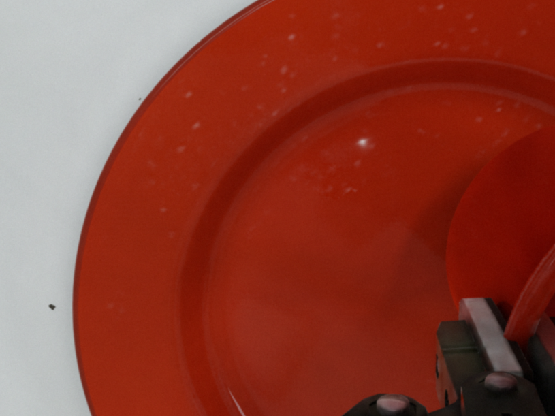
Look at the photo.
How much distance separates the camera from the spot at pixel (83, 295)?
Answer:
Approximately 25.8 centimetres.
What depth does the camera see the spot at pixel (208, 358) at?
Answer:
Around 28.4 centimetres.
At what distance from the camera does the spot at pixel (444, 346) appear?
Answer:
Roughly 14.6 centimetres from the viewpoint.
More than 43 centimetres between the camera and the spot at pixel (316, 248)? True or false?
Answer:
False
